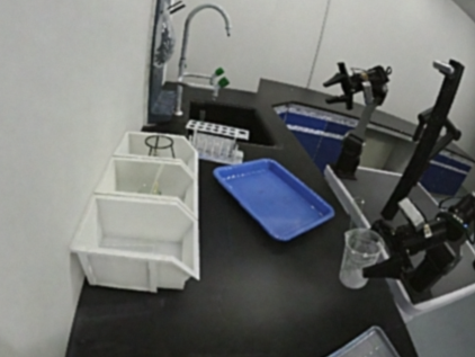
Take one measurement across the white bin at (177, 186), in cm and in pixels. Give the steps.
Real span ≈ 24.4 cm
Edge pixels: (104, 170), (198, 193)
Span in pixels = √((198 - 104)² + (193 - 170)²) = 97 px
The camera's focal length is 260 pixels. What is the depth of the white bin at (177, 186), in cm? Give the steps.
Depth = focal length × real span / span in pixels = 260 × 24.4 / 97 = 65.4 cm
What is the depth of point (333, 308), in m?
0.50
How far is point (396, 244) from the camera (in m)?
0.39
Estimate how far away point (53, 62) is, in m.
0.26
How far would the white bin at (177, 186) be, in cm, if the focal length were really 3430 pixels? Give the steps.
Depth = focal length × real span / span in pixels = 3430 × 24.4 / 97 = 862.8 cm
